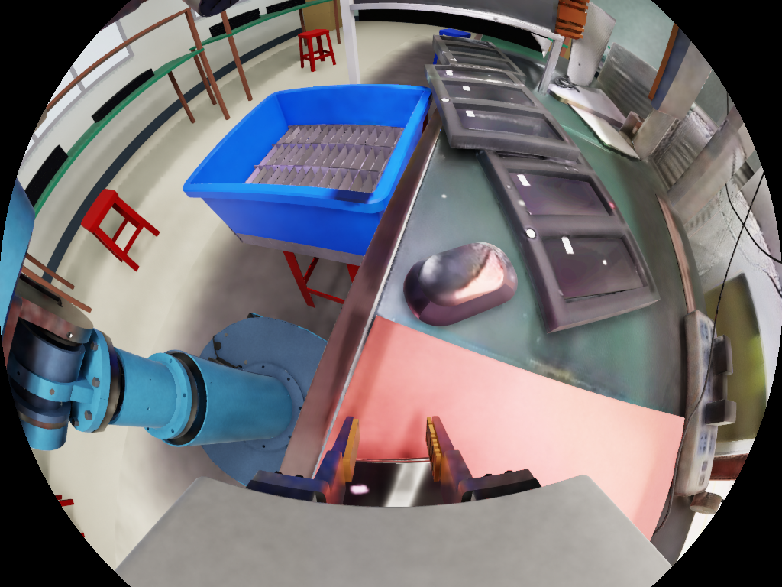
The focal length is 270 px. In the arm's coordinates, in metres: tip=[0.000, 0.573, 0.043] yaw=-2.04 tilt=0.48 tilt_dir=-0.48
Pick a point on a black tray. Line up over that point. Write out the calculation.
Black tray: pixel (539, 274)
Where the gripper would land: (392, 425)
Offset right in the image ≈ 0.156 m
Offset up in the image ≈ 0.135 m
Image right, in the arm's axes = (cos(yaw), sin(yaw)) = (cos(-2.04), sin(-2.04)) = (-0.452, -0.892)
Image up, in the arm's axes = (-sin(yaw), cos(yaw)) = (0.892, -0.452)
Move = offset right × image right + offset up × image up = 0.156 × (-0.452, -0.892) + 0.135 × (0.892, -0.452) = (0.050, -0.200) m
Target = tip + move = (0.000, 0.573) + (0.050, -0.200) = (0.050, 0.373) m
Length of the move = √(0.050² + (-0.200)²) = 0.206 m
Lined up to begin with (within 0.02 m)? 0.206 ≥ 0.02, so no
